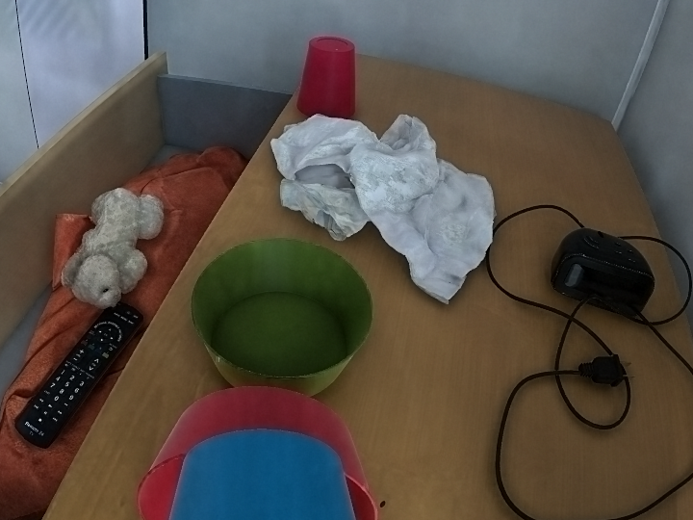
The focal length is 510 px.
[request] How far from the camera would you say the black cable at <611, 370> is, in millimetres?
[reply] 363 millimetres
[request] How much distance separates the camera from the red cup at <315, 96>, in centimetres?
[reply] 58 centimetres
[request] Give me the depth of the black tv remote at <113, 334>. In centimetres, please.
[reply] 56 centimetres
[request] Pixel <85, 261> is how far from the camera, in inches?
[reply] 22 inches
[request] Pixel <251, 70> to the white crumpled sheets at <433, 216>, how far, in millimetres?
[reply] 617 millimetres
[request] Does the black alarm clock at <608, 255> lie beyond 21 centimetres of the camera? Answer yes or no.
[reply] yes
